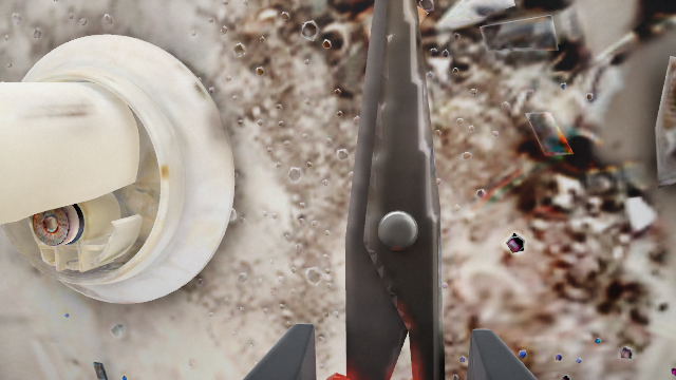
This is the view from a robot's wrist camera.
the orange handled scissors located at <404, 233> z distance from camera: 110 mm
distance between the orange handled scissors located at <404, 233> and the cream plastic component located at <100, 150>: 101 mm
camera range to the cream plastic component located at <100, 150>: 186 mm
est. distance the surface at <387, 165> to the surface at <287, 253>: 101 mm
